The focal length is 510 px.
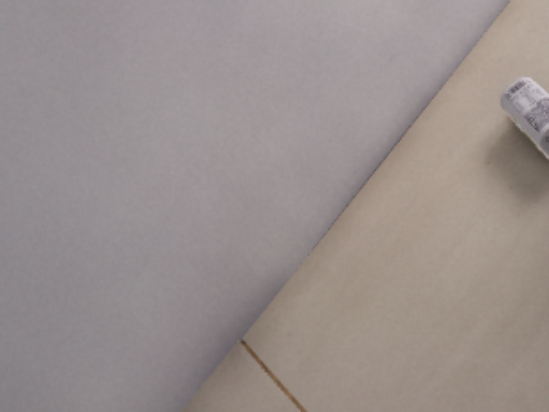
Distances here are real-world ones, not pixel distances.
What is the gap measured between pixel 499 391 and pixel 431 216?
0.282 m

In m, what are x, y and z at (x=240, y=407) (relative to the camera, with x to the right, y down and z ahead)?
(-0.057, 0.312, 0.748)

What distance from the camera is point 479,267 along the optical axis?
619 mm

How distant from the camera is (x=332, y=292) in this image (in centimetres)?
75.9

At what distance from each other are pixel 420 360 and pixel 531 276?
0.177m

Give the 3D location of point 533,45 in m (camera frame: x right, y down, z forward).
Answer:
(0.431, -0.278, 0.753)

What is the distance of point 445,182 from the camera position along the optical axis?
0.729 meters

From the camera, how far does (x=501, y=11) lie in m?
0.847

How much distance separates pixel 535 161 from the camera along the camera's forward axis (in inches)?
25.32

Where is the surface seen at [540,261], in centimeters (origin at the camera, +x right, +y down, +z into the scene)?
(32.7, 6.6, 56.4)

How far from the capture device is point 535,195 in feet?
2.024

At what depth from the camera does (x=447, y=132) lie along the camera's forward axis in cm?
78.0

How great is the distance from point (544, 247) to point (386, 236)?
0.245 meters

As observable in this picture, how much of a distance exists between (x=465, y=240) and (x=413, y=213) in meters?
0.105

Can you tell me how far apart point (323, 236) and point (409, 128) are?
0.236 metres

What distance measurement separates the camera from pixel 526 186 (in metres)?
0.633

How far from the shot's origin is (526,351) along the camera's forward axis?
0.518m
